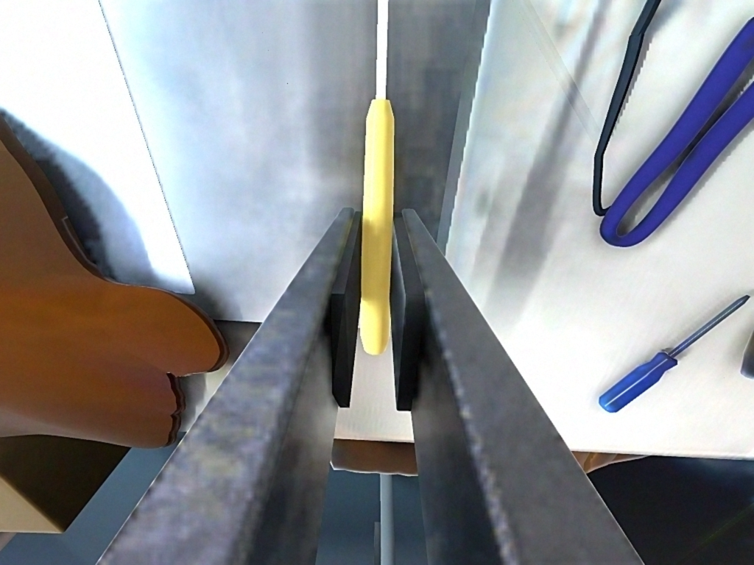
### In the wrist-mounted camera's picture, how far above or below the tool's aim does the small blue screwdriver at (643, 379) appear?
Down 9.5 centimeters

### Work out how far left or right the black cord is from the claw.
Right 9.1 centimeters

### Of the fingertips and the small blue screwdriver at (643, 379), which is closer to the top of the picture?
The fingertips

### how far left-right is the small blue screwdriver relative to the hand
Right 16.1 centimeters

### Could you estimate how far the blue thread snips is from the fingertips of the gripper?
14.4 centimeters

